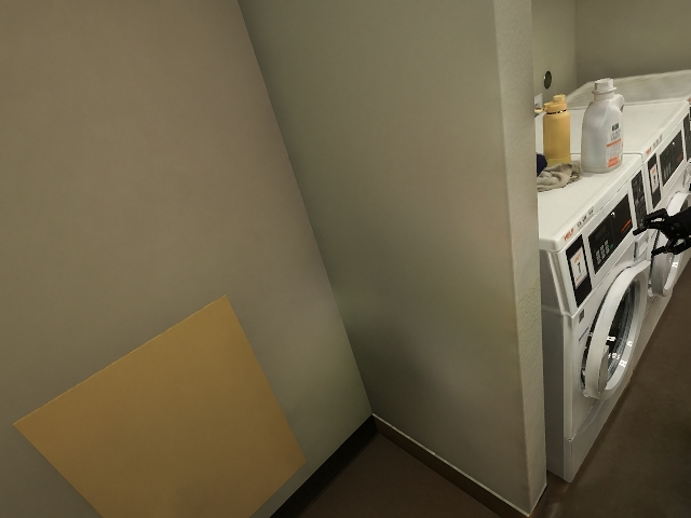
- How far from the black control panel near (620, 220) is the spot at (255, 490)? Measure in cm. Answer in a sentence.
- Measured point to point, the spot at (255, 490) and the black control panel near (620, 220) are 168 centimeters apart.
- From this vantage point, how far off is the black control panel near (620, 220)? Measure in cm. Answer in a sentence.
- The camera's distance to the black control panel near (620, 220) comes out to 132 centimeters.
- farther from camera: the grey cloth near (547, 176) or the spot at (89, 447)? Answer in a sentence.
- Of the pair the grey cloth near (547, 176) and the spot at (89, 447), the one farther out is the grey cloth near (547, 176).
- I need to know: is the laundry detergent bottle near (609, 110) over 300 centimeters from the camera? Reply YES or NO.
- NO
